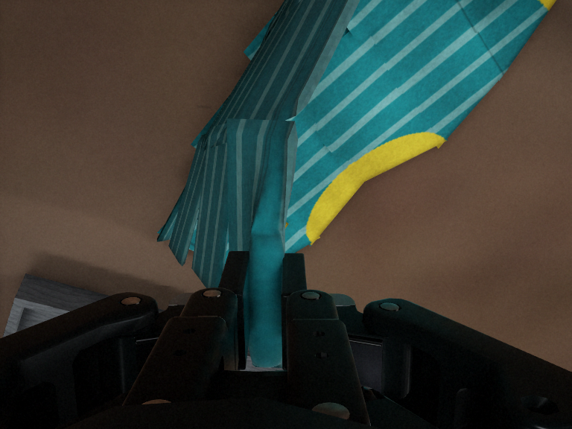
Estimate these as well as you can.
- Depth to point (x=370, y=229), please. Round it.
- 0.58 m.
- Distance, point (x=169, y=168) to point (x=291, y=243)? Round it.
- 0.14 m.
- How far back from the lens is point (x=160, y=67)? Round it.
- 0.47 m.
- depth of point (x=169, y=168)
Round it.
- 0.52 m.
